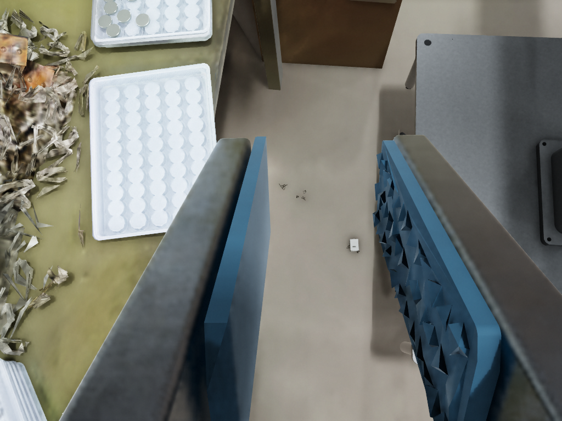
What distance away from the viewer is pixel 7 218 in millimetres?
353

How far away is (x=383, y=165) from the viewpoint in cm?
8.1

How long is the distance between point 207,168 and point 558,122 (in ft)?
2.88

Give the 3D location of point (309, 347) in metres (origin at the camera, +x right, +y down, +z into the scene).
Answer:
(0.061, 0.290, 1.002)

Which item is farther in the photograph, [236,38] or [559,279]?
[236,38]

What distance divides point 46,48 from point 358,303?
31.35 inches

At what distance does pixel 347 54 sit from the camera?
1093 millimetres

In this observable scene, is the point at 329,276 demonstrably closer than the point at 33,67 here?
No

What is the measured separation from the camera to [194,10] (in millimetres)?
374

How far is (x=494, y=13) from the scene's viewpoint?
1156 millimetres

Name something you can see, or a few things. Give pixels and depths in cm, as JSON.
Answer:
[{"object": "white tray", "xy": [165, 40], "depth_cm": 37.5}]

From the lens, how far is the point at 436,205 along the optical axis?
6.0cm

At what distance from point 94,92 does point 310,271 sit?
0.74 meters

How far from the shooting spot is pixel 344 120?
111.4cm

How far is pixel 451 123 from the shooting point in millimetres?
807

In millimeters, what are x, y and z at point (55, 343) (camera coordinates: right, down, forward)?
(-159, 94, 335)

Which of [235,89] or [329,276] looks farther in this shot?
[235,89]

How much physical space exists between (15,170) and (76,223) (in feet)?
0.19
